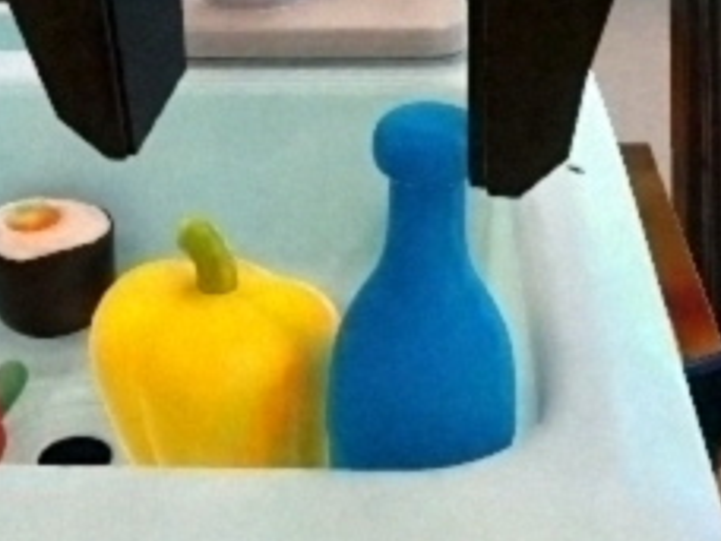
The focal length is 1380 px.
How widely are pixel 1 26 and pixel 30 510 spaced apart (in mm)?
247

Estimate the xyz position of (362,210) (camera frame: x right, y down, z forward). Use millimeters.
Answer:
(0, -16, 378)

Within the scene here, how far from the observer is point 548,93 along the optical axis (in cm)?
15.5

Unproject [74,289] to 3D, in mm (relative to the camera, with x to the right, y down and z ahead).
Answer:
(-74, 5, 353)

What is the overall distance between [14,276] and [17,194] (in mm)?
39

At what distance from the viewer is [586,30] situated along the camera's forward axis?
149 mm

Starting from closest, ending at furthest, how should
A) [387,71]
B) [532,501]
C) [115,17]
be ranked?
[115,17] → [532,501] → [387,71]

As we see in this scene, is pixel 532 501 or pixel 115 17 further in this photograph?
pixel 532 501

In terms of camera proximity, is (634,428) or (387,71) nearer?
(634,428)

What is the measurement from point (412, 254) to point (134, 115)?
0.208 ft

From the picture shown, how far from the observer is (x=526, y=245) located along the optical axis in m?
0.28

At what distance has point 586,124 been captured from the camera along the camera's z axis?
336 mm

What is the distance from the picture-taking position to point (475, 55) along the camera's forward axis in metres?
0.15

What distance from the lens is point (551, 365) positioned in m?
0.24

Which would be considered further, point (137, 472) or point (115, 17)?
point (137, 472)

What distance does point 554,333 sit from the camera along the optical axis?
0.825ft

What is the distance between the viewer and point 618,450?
0.22 metres

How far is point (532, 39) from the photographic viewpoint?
5.96 inches

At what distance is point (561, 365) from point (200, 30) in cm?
17.3

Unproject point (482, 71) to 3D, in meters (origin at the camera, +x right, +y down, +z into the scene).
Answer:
(0.014, -0.022, 0.156)

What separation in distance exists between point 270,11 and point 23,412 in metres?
0.13

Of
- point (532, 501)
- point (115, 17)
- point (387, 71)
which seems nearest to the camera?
point (115, 17)

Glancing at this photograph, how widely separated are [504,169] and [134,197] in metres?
0.23
